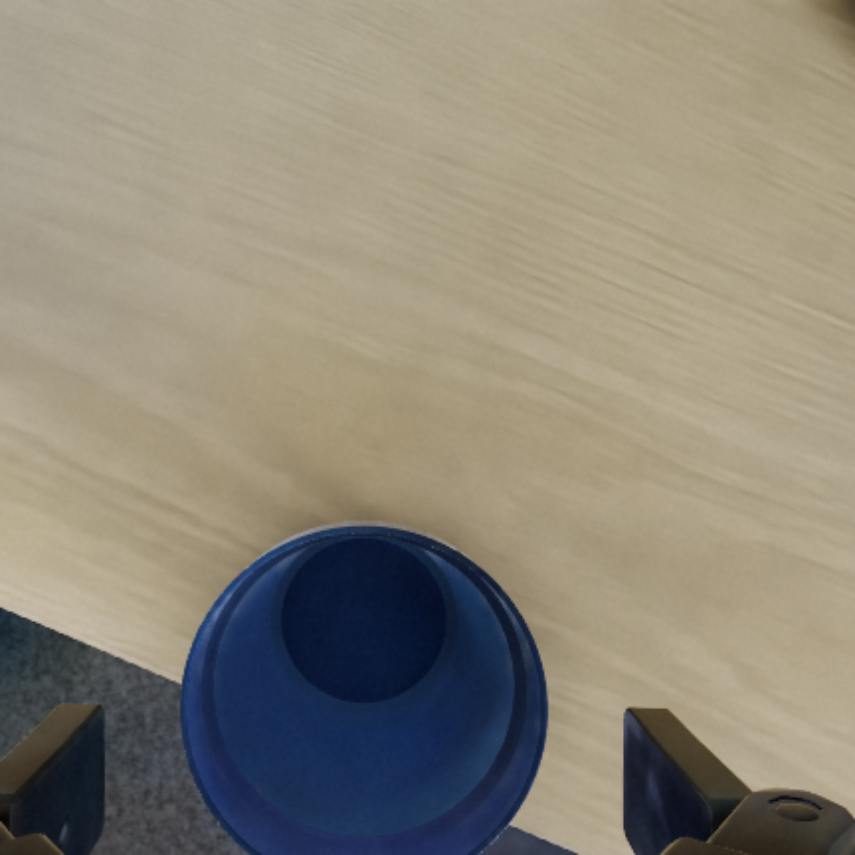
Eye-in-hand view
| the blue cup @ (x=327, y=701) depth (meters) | 0.253 |
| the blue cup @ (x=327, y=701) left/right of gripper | left |
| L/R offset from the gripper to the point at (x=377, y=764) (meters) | right 0.004 |
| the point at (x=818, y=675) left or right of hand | right |
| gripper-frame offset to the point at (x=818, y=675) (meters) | right 0.138, down 0.018 and forward 0.102 |
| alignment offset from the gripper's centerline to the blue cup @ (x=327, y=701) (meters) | left 0.010 and down 0.025 |
